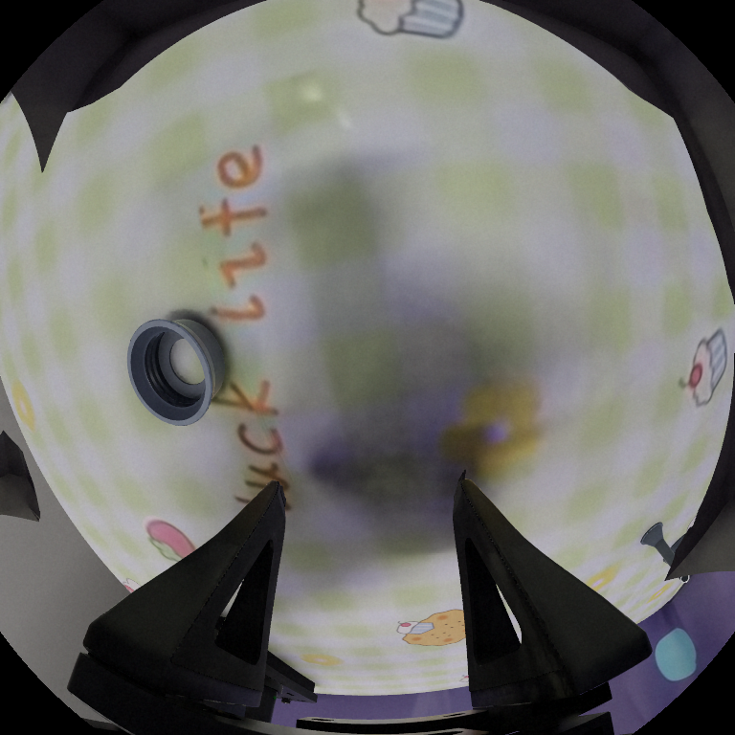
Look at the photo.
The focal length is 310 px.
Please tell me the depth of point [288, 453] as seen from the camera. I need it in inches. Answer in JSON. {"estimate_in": 4.3}
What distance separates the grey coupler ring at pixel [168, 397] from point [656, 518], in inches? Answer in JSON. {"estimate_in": 10.8}
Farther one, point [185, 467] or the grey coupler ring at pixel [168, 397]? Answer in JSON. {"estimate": "point [185, 467]"}
